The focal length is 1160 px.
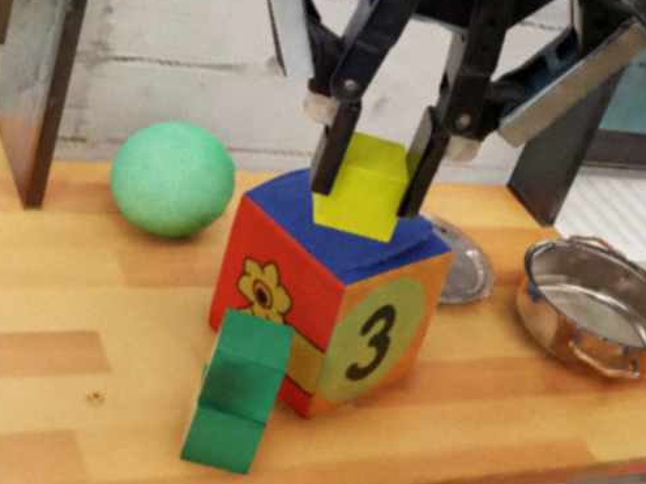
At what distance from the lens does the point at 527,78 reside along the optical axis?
0.404 m

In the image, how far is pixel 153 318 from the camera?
0.555m

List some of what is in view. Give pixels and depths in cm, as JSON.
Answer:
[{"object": "yellow cube", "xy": [372, 210], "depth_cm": 41.5}, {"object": "green block", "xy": [242, 362], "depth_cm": 45.9}, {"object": "silver pan", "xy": [576, 304], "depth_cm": 68.7}]

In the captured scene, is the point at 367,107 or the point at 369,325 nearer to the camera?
the point at 369,325

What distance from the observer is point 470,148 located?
401mm

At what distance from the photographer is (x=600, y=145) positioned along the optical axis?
2.798 ft

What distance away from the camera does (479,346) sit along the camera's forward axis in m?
0.622

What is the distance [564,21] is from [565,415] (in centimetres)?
26.3

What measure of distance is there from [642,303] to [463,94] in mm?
347

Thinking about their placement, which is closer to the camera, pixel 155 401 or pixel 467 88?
pixel 467 88

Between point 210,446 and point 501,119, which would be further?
point 210,446

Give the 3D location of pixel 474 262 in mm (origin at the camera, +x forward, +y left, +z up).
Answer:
(690, -91, -12)

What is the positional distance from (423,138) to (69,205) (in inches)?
10.49

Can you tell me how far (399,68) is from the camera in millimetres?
695

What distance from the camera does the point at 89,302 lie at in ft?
1.807

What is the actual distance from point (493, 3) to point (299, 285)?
0.601 feet

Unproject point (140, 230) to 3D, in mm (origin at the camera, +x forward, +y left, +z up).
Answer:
(612, 96, 6)

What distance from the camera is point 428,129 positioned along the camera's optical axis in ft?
1.313
